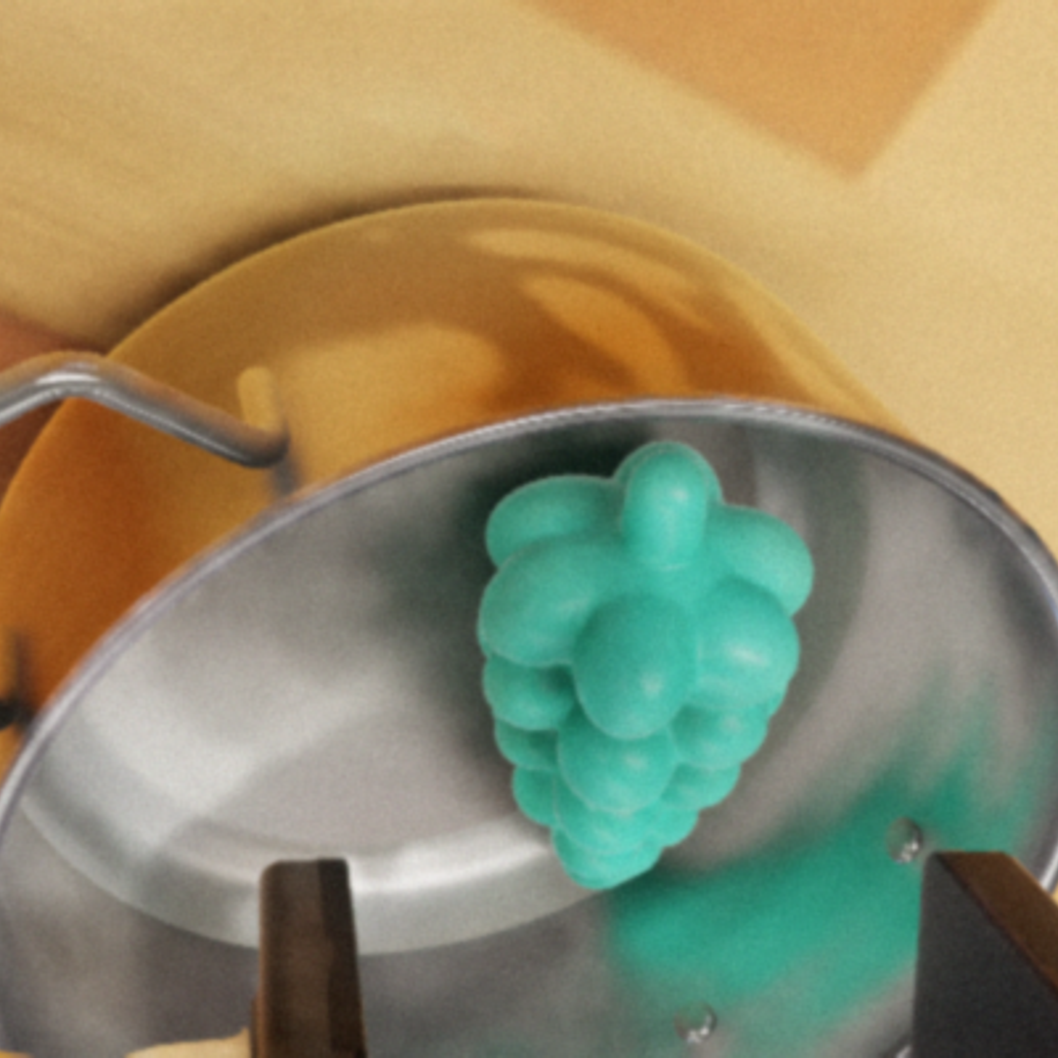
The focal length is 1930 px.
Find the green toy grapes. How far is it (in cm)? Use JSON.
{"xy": [691, 601], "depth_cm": 22.7}
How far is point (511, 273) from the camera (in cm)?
20.5
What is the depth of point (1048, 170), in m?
0.247
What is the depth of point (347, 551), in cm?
25.7
